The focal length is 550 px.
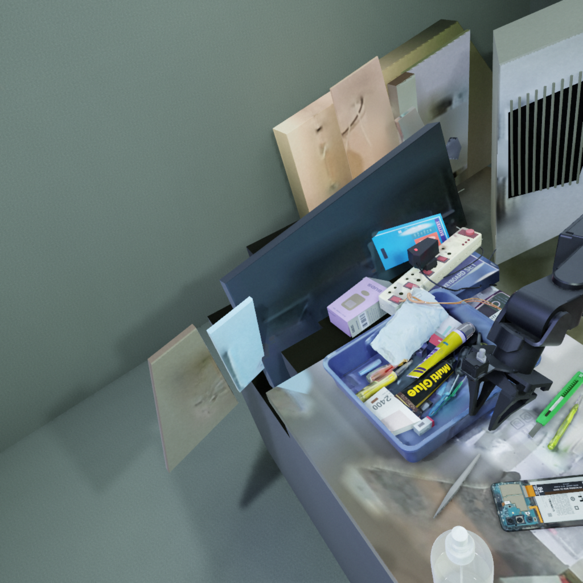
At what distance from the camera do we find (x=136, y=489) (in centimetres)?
193.2

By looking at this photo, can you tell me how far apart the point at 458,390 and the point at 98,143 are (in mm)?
1496

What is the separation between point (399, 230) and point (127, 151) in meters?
1.18

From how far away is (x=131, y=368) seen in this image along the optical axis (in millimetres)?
2388

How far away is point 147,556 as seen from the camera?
1.74 m

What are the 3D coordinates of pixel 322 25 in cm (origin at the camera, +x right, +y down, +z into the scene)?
(12.4, -106.3, 218.3)

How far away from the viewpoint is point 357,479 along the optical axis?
88.7 centimetres

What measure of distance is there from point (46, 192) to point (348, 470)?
1.48m

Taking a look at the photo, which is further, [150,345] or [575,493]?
[150,345]

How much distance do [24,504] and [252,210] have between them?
4.718ft

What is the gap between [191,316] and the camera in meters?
2.45

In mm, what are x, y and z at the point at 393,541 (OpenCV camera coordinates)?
(150, 367, 801)

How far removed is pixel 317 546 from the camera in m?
1.64

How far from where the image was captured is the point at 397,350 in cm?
103.2

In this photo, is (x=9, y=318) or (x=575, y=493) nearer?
(x=575, y=493)

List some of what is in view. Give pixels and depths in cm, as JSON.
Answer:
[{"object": "pale plastic packet", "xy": [413, 329], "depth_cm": 104.1}, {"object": "silver tweezers", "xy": [456, 484], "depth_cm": 83.6}, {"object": "disassembled phone", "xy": [565, 507], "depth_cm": 77.6}]

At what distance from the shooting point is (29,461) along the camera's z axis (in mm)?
2137

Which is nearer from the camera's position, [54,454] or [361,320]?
[361,320]
